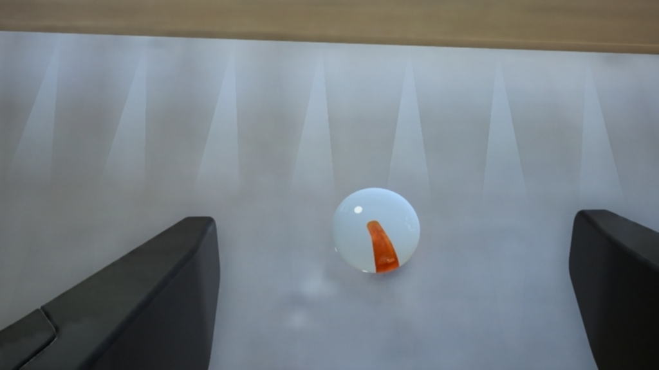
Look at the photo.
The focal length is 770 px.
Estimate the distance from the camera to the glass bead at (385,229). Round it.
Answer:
15 centimetres.
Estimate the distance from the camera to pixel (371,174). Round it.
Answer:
17 centimetres.
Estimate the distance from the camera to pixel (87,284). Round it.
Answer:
8 centimetres.
